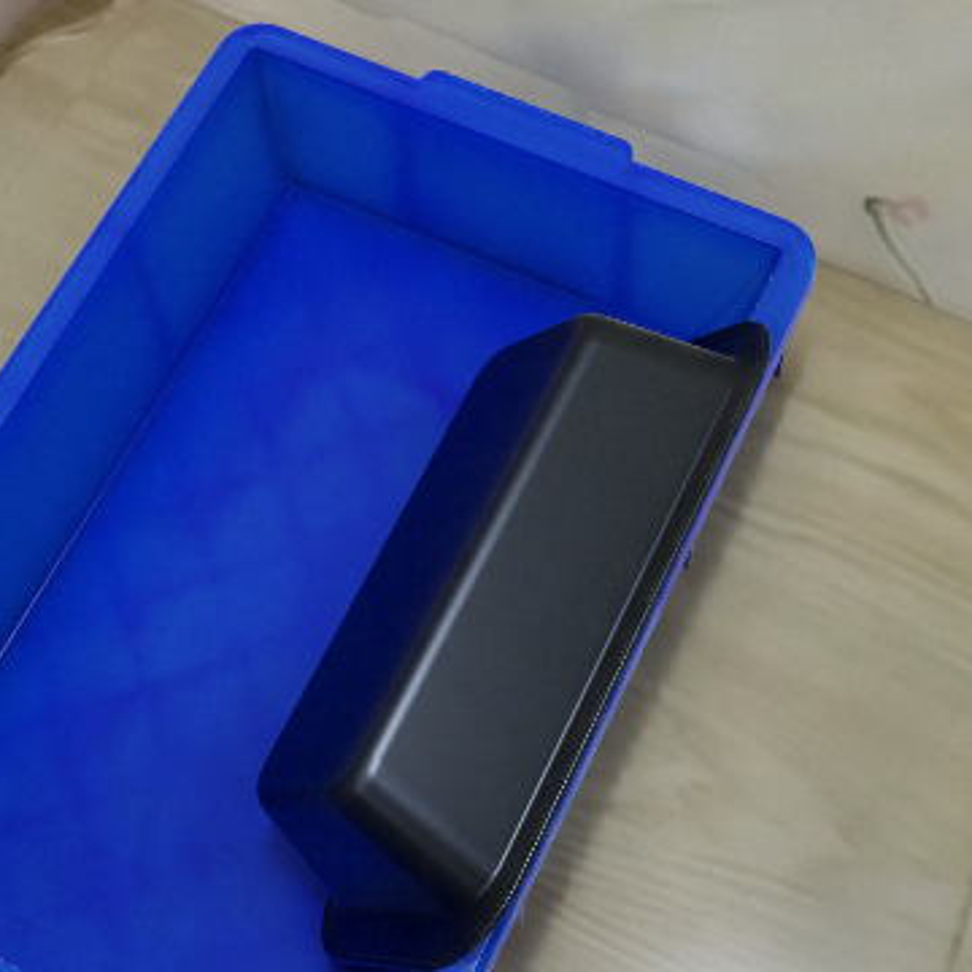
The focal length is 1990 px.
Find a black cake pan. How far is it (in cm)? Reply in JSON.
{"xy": [417, 738], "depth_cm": 61.4}
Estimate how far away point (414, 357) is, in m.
0.808
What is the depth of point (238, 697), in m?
0.744
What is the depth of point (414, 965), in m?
0.622
